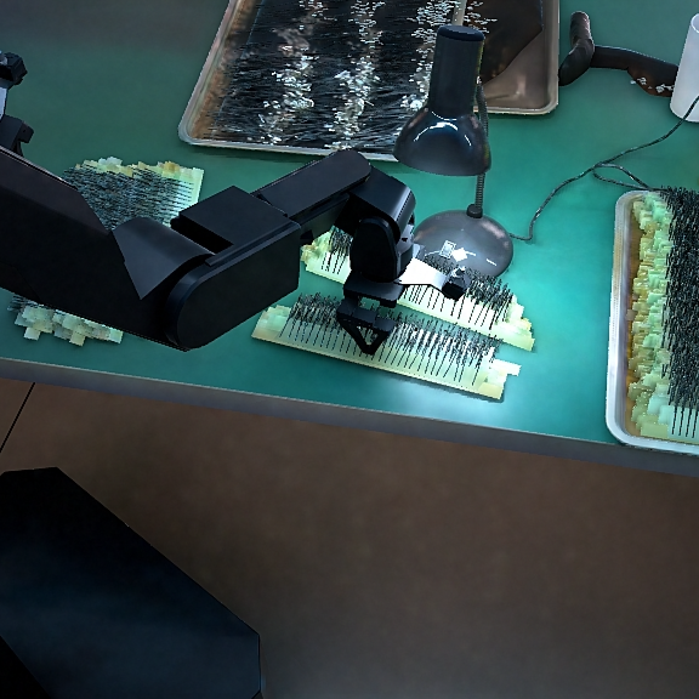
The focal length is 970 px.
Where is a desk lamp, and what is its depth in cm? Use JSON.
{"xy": [454, 91], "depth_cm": 105.2}
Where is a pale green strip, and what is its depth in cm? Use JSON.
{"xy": [470, 382], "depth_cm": 117.9}
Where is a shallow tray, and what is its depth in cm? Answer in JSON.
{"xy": [620, 288], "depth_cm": 126.4}
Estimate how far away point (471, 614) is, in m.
1.781
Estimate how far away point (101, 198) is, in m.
1.351
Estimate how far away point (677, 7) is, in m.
1.710
